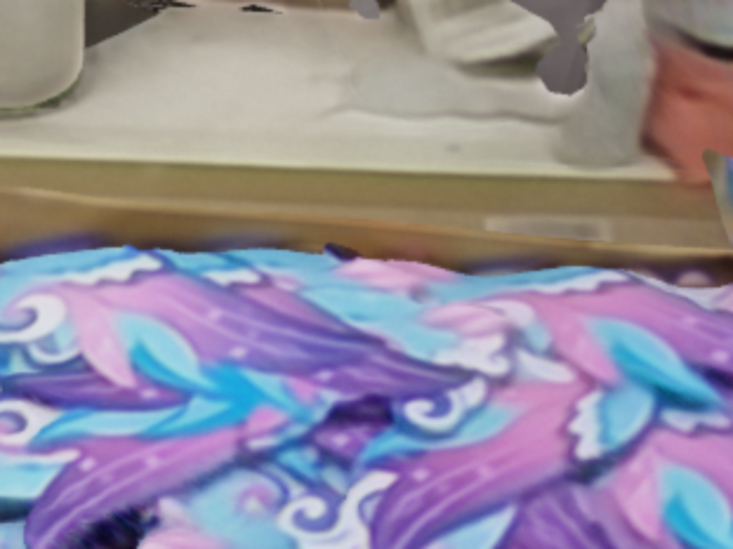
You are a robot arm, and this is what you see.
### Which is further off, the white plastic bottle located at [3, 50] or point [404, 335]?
white plastic bottle located at [3, 50]

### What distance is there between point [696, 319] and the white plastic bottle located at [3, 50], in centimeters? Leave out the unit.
30.6

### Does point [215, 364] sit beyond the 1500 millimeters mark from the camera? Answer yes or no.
No.

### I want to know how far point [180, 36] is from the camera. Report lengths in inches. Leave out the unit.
36.9

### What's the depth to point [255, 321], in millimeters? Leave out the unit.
736

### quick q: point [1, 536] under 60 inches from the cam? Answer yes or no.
Yes.

